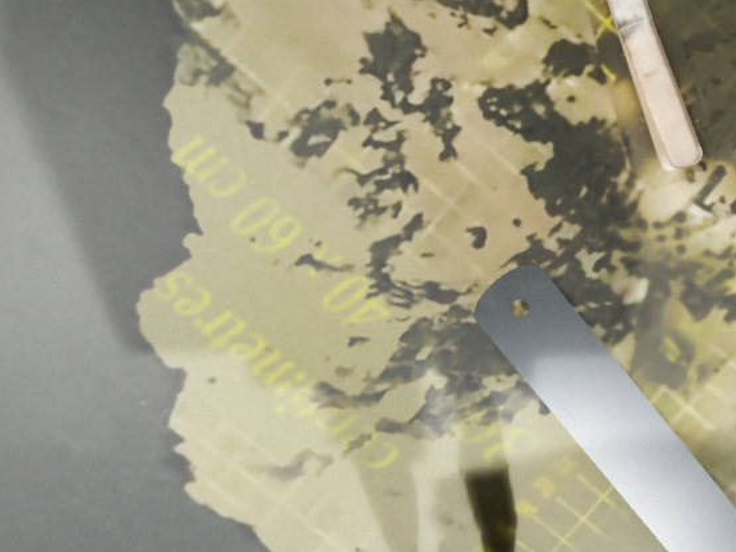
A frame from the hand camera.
Q1. distance from camera to the steel ruler at (620, 430), in inches?
A1. 6.9 in

Q2. the depth at the wooden stick at (667, 103), in inches?
A2. 6.4 in

Q3. Please tell me the depth of the point at (246, 52) as seen from the camera. Use inches.
A3. 7.3 in

Q4. What's the depth of the point at (623, 3) in this frame, in inches?
A4. 6.5 in

Q5. How far is the steel ruler at (620, 430) from the wooden stick at (667, 103), in inches?
A5. 4.0 in

Q6. I'd like the distance from the camera to the point at (576, 215). Use inches.
A6. 6.9 in

Q7. Does the gap between the lens and the point at (222, 408) exceed 20 in? Reply YES or NO.
A7. NO

Q8. Tell me how far into the scene the point at (318, 330) sits, measured from the camera. Use inches.
A8. 7.4 in

